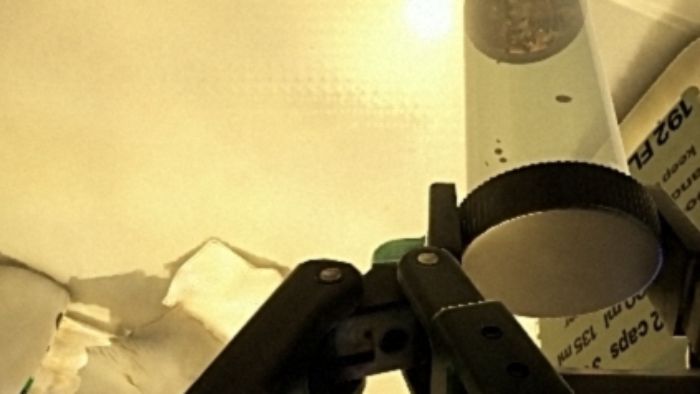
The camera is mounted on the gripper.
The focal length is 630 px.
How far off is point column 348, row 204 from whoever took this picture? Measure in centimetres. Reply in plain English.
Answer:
Point column 348, row 204 appears at a camera distance of 39.4 cm.
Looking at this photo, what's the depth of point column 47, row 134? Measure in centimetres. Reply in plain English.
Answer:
The distance from the camera to point column 47, row 134 is 36.9 cm.
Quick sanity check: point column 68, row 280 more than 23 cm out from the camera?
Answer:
yes
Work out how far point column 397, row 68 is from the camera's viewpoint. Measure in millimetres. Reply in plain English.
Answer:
The distance between the lens and point column 397, row 68 is 308 mm.
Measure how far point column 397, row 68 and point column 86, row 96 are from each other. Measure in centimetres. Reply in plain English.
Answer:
Point column 397, row 68 and point column 86, row 96 are 16.4 cm apart.
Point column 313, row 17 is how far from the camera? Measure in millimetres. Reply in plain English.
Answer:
Point column 313, row 17 sits 290 mm from the camera.
